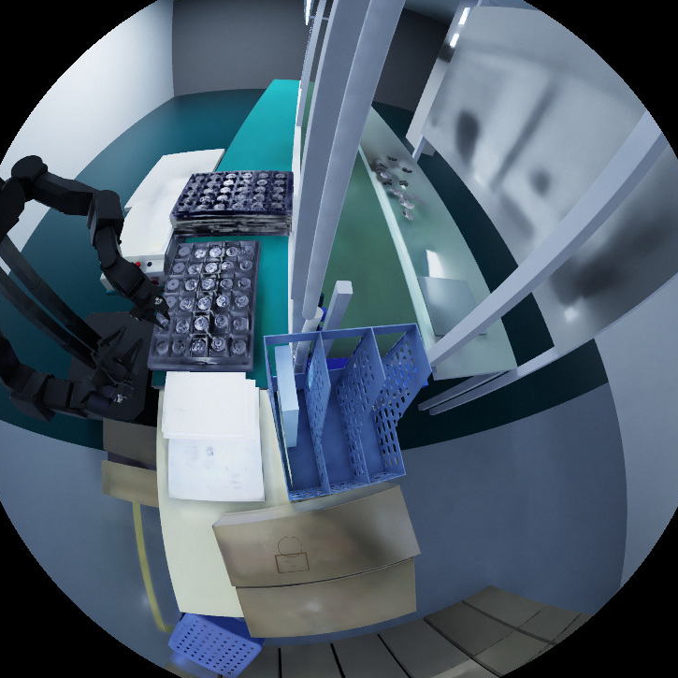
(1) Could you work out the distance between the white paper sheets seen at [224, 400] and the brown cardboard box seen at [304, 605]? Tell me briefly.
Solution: ~489 millimetres
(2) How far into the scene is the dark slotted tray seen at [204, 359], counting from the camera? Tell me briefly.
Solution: Roughly 597 millimetres.
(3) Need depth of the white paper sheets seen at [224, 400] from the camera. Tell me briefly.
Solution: Approximately 557 millimetres.
